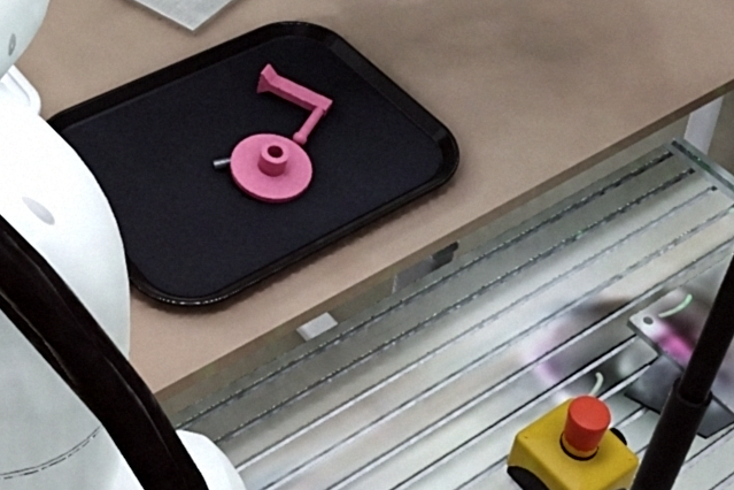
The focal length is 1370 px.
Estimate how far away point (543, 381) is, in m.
1.244
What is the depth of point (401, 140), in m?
1.283
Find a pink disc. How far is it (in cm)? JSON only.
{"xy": [250, 166], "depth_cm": 123.2}
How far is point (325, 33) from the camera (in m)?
1.387
